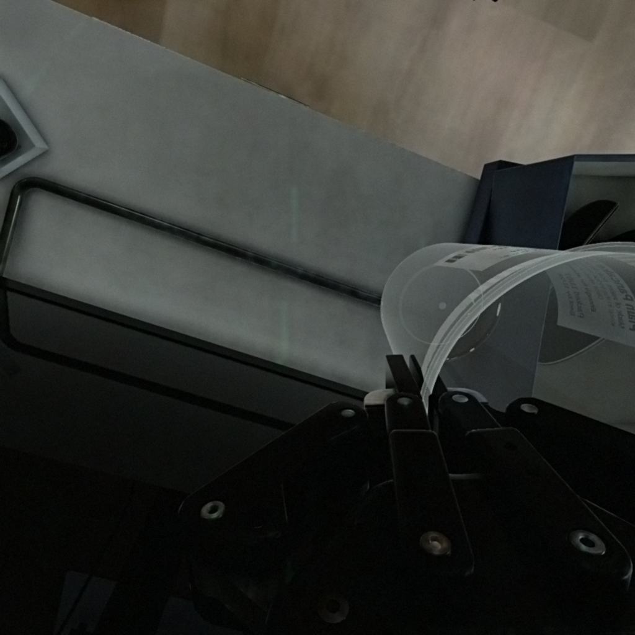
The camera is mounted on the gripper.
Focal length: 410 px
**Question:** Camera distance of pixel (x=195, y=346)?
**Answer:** I'd estimate 416 mm.

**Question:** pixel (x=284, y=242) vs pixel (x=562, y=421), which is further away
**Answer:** That's pixel (x=284, y=242).

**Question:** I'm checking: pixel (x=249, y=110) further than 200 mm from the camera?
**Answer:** Yes.

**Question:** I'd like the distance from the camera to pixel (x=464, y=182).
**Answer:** Approximately 426 mm.

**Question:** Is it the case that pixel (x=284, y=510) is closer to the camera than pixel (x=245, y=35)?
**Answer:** Yes.

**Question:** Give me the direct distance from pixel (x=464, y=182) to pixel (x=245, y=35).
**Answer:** Roughly 727 mm.

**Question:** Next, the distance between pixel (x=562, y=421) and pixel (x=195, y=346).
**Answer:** Looks like 362 mm.

